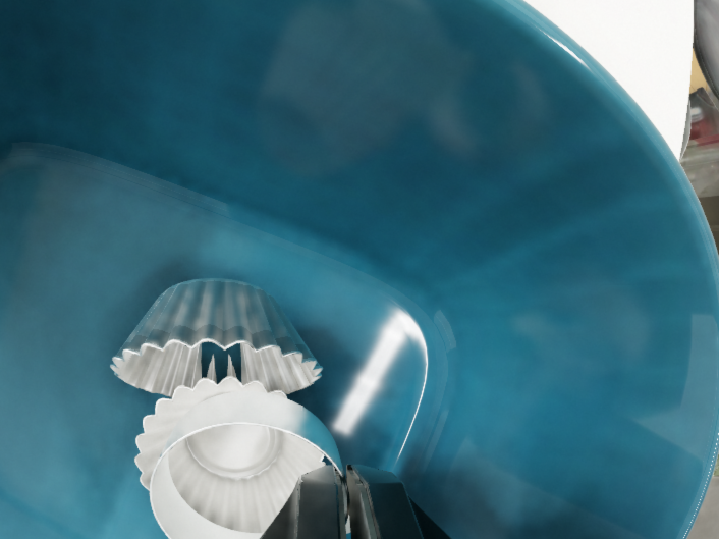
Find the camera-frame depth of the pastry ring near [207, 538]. 9.1 cm
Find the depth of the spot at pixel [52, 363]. 10.4 cm
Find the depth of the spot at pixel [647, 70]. 17.7 cm
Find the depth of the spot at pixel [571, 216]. 7.8 cm
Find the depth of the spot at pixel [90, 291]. 10.8 cm
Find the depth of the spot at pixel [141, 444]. 9.4 cm
